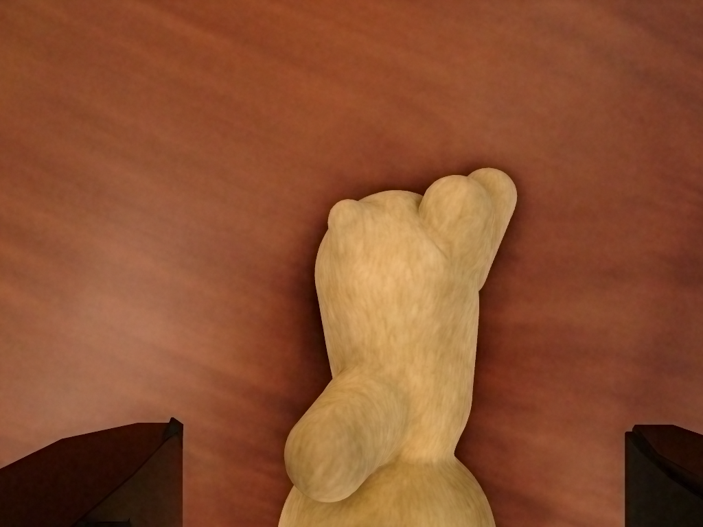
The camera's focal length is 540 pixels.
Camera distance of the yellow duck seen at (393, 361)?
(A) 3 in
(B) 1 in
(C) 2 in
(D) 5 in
A

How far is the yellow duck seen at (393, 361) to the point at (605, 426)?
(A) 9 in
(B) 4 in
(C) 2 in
C

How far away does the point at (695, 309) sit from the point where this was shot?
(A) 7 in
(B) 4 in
B

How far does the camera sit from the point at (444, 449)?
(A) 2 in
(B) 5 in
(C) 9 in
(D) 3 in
D

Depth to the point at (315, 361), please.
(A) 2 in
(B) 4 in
B

